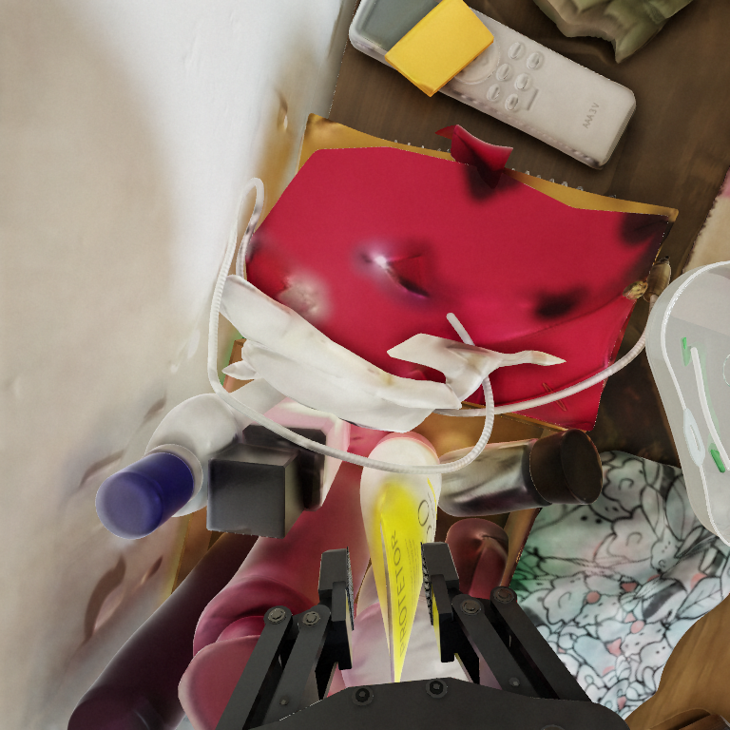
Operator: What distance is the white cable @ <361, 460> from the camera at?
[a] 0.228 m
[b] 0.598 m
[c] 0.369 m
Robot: [a]
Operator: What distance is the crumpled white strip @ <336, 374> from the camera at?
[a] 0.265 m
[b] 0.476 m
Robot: [a]
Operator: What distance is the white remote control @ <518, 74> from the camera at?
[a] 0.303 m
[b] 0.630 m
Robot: [a]
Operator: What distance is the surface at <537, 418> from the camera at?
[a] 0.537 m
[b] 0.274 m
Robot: [b]
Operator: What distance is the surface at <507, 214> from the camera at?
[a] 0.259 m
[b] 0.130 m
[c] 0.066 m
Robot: [a]
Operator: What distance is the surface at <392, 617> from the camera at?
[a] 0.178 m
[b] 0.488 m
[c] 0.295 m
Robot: [a]
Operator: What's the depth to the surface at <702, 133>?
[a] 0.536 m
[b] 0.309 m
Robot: [b]
